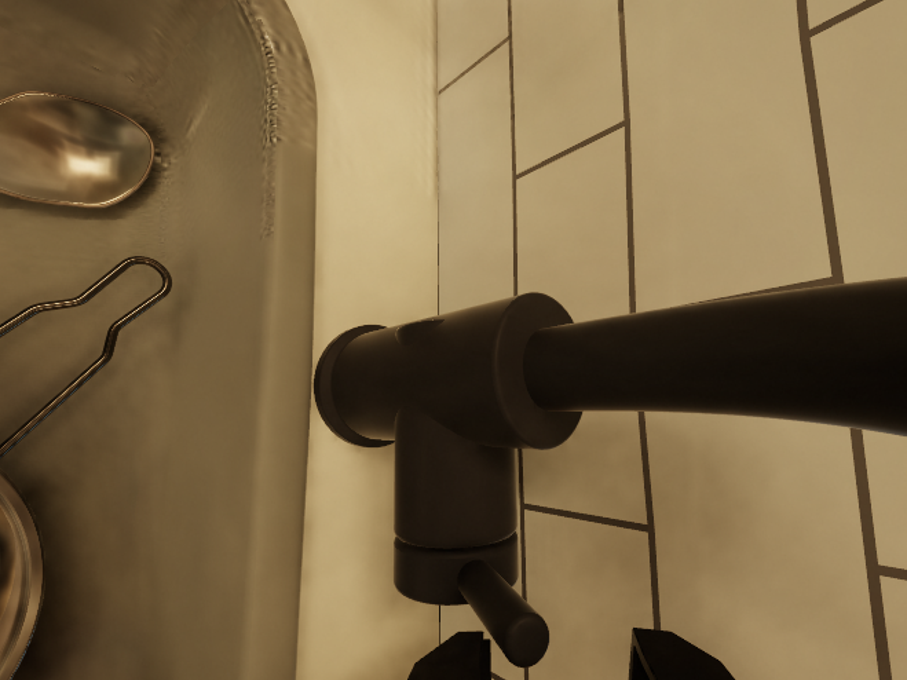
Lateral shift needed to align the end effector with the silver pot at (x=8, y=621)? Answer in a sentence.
It comes to 128 millimeters to the left.
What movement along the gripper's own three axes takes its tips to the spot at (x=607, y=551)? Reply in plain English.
17 millimeters to the right, 3 millimeters up and 31 millimeters forward, gripper frame.
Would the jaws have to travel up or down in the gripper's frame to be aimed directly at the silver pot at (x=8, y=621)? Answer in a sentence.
For pointing at the silver pot at (x=8, y=621), the required vertical shift in the tool frame is down.
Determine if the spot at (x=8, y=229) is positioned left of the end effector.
Yes.
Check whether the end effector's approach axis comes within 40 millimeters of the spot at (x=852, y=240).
No.
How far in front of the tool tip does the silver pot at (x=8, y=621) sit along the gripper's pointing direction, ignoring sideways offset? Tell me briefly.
29 millimeters ahead.
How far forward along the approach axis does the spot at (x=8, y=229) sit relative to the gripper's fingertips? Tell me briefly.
65 millimeters more.
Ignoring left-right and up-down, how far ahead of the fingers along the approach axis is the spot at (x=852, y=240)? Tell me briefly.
Looks like 15 millimeters.
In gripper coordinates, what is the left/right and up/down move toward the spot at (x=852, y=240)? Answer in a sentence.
The sideways and vertical offset from the gripper's axis to the spot at (x=852, y=240) is 54 millimeters to the right and 74 millimeters up.
